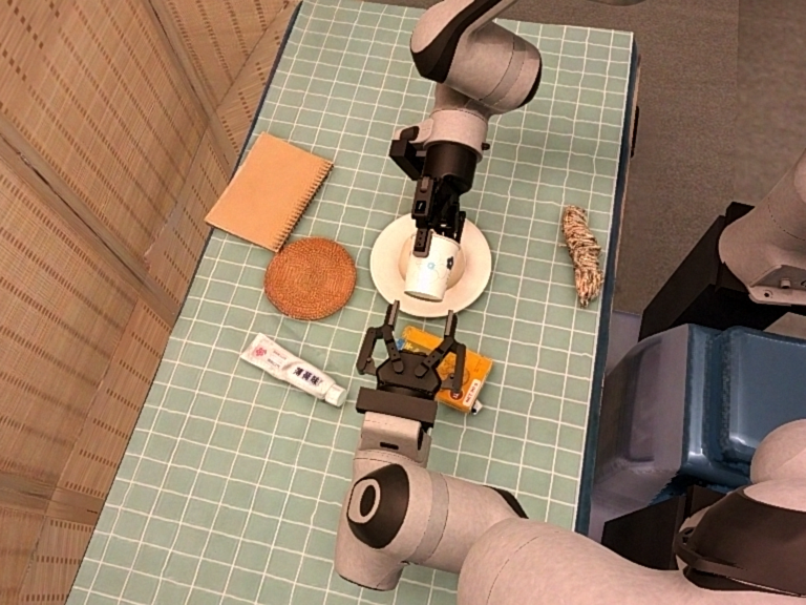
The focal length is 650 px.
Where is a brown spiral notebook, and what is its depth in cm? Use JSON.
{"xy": [266, 211], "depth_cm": 116.6}
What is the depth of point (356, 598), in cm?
91.9
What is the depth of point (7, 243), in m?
1.067
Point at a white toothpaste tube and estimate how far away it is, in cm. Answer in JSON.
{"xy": [275, 358], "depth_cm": 105.0}
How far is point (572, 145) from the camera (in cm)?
121.5
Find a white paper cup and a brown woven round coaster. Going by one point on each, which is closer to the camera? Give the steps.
White paper cup: at (423, 272), depth: about 88.1 cm
Brown woven round coaster: at (319, 280), depth: about 111.1 cm
Depths: 88.1 < 111.1
Answer: white paper cup
